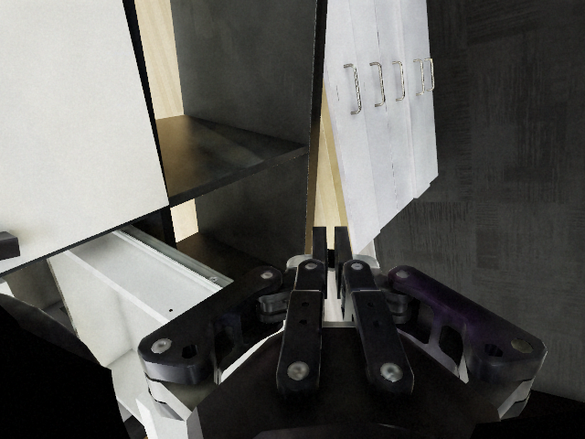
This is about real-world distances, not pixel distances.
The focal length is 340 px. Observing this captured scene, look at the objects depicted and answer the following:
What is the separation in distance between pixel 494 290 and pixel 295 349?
1.671m

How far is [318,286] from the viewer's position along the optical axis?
132 mm

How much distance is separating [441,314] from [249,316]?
76 millimetres

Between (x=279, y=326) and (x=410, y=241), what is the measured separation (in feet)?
5.308

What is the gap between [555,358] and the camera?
1414mm

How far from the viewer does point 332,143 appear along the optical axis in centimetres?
73.7

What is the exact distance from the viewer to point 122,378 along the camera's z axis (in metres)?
0.585

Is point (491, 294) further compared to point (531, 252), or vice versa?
point (491, 294)

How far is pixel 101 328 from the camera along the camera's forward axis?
1.886ft

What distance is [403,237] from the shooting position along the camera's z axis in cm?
166.7

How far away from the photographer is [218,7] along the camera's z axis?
70.9 centimetres

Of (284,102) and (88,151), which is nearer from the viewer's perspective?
(88,151)

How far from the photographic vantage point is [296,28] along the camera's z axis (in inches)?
24.53

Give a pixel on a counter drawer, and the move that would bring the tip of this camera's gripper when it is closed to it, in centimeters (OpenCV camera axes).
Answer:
(372, 105), offset (18.8, -30.9, 68.3)

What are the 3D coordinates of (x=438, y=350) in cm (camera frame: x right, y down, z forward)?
(5.6, 5.0, 12.7)

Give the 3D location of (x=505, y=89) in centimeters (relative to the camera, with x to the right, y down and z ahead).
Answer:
(76.9, -46.8, 117.4)

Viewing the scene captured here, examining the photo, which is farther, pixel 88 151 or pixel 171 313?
pixel 88 151

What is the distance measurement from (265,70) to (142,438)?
0.693m
